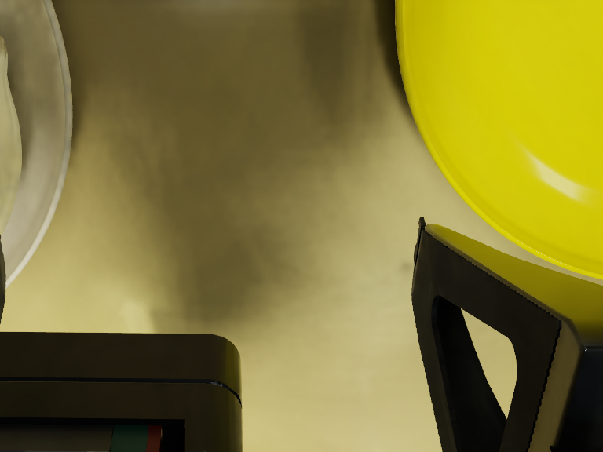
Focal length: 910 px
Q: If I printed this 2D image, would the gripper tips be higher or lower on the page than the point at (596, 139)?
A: lower
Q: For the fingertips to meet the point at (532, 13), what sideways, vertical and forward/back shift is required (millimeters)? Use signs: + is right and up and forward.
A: [+98, +18, +108]
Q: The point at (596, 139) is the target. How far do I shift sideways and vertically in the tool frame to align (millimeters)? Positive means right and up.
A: [+125, -23]
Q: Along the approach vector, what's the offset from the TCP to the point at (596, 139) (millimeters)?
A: 107
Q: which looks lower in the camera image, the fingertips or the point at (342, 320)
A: the point at (342, 320)
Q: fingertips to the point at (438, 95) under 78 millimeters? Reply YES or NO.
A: NO
